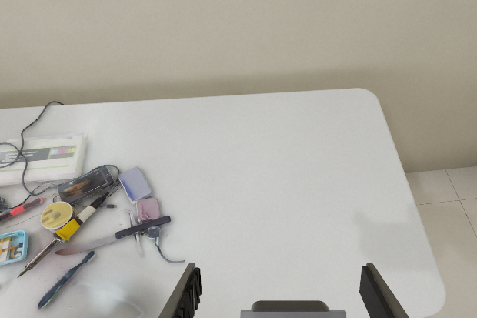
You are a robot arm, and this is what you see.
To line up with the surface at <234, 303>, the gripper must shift left.
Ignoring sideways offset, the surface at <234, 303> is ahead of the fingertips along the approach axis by 33.2 centimeters.
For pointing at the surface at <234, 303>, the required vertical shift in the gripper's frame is down.
